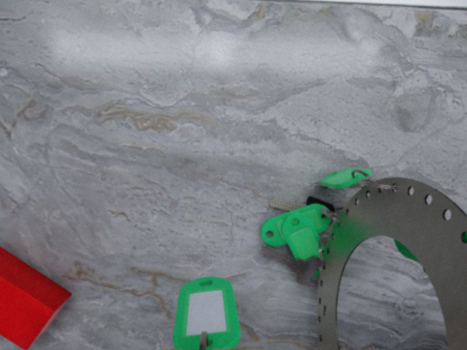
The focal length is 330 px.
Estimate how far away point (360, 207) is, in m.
0.179
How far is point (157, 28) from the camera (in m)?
0.223
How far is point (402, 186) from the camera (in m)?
0.145
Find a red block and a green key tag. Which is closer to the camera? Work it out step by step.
Red block: pixel (21, 305), depth: about 19.8 cm
Green key tag: pixel (205, 319), depth: about 11.4 cm
Comparison: 11.4 < 19.8
Answer: green key tag
